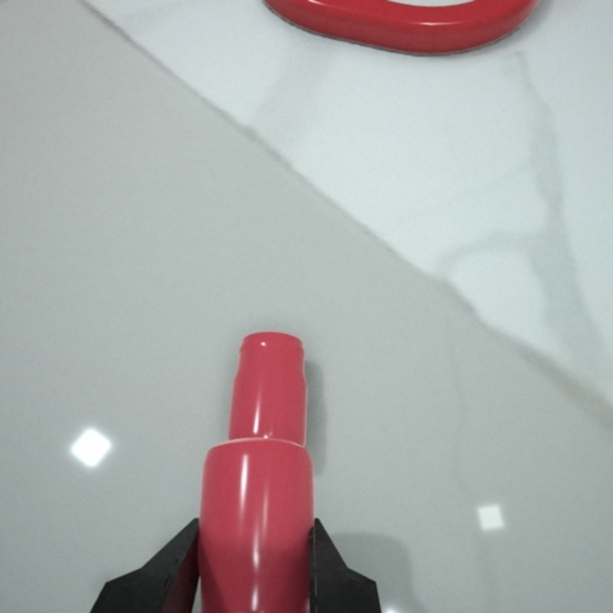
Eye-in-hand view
1. Find the depth of the spot at 311,5.
30.0 centimeters
2. Tell me the distance from the viewpoint to the spot at 450,20.
28.9 centimeters
3. Kindly provide the distance between the spot at 300,427 and the spot at 334,23.
22.4 centimeters
4. Please determine how far apart the spot at 311,5 and the spot at 450,20 are.
7.4 centimeters
5. Which has the larger distance to the camera, the spot at 334,23 or the spot at 231,433?
The spot at 334,23
6. What depth would a depth sensor at the camera report for the spot at 278,484?
12.6 centimeters
